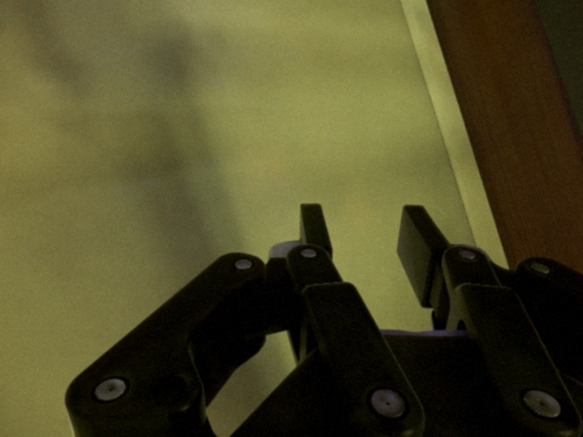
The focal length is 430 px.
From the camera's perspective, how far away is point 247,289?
0.11 meters

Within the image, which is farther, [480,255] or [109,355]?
[480,255]

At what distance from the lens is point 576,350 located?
116mm

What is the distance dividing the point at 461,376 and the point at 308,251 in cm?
5.1

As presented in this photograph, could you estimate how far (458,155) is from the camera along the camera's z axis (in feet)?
4.37

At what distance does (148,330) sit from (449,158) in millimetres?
1340

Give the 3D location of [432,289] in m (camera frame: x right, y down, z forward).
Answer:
(0.044, 0.022, 0.135)

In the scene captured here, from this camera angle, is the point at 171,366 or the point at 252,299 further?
the point at 252,299

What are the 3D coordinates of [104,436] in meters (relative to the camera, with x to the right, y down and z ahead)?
(-0.031, 0.037, 0.073)

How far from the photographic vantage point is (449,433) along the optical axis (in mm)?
72

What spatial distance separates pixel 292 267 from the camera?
0.378ft

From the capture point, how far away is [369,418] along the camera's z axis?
0.218 feet

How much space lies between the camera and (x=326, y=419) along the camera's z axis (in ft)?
0.24

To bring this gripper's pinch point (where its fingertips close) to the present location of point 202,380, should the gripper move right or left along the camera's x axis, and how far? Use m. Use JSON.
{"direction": "left", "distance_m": 0.048}

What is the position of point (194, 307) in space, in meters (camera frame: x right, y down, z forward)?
(-0.022, 0.020, 0.098)

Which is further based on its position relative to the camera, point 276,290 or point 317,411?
point 276,290

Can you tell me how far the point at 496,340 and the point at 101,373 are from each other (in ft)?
0.24

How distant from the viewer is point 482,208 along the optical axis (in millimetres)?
1360

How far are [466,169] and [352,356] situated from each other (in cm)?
138.8

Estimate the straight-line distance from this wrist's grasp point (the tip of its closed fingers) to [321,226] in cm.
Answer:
3.0

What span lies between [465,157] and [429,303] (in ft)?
4.39

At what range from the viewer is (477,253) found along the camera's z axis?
12.4cm

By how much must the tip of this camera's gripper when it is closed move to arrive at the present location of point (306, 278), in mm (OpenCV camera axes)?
(-23, 12, -60)

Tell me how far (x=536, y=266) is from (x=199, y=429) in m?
0.10
